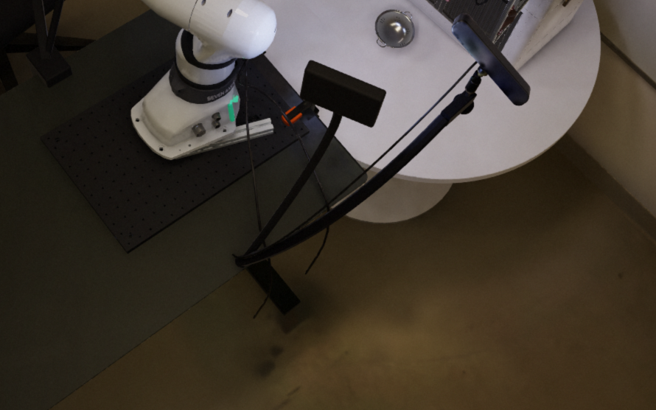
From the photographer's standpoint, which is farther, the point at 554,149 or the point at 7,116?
the point at 554,149

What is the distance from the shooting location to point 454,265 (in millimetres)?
2812

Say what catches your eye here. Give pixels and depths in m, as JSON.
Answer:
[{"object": "small colander", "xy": [391, 32], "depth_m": 2.217}]

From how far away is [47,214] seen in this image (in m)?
1.760

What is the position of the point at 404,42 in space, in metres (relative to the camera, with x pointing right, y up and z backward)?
(0.187, 0.398, -2.204)

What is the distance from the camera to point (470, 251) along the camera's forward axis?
283.8 centimetres

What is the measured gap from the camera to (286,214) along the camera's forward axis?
1.824 m

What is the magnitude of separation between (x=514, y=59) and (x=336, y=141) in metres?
0.532

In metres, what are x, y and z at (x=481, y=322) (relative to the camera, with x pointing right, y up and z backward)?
(0.472, -0.361, -2.750)

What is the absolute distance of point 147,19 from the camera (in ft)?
6.425

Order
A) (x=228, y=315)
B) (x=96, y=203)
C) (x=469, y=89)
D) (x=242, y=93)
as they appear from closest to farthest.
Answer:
(x=469, y=89) < (x=96, y=203) < (x=242, y=93) < (x=228, y=315)

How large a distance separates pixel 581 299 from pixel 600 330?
0.110 metres

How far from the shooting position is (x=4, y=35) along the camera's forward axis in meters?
2.400

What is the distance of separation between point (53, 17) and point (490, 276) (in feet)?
5.168

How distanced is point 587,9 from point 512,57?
360 millimetres

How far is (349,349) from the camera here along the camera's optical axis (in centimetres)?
266.4

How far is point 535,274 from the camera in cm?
283.6

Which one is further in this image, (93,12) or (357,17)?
(93,12)
